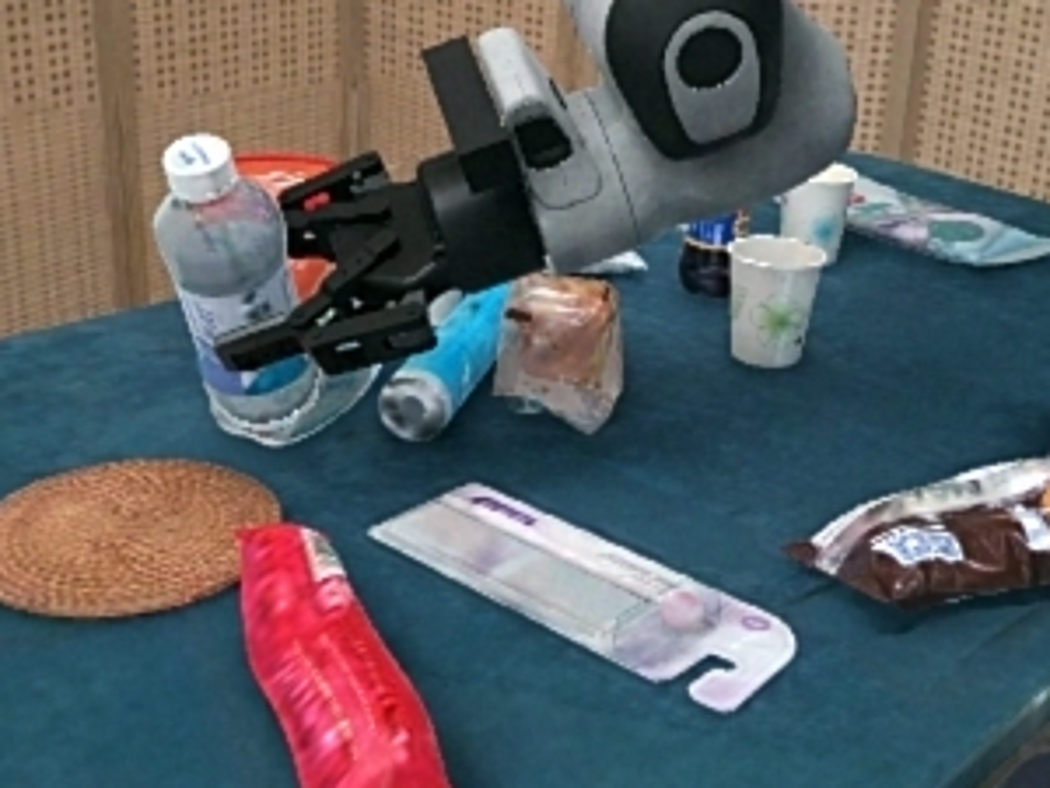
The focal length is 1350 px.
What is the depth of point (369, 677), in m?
0.568
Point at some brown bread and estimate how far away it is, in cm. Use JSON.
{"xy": [547, 337], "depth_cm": 90.3}
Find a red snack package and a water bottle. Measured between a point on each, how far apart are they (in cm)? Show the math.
Red snack package: at (295, 600), depth ~ 62.6 cm
Water bottle: at (215, 260), depth ~ 63.1 cm
Gap across the image ~ 16.3 cm
Depth gap = 63.1 - 62.6 = 0.5 cm
Distance = sqrt(gap across the image**2 + depth gap**2) = sqrt(16.3**2 + 0.5**2) = 16.3 cm
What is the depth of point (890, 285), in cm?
121.3
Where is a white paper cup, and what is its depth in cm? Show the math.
Pixel: (775, 306)
Opposite edges: (777, 239), (777, 366)
Apparent size = 366 - 239 = 127 px
Actual size ~ 10.2 cm
Depth = focal length * actual size / apparent size = 1350 * 10.2 / 127 = 108.4 cm
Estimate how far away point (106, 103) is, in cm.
184.6
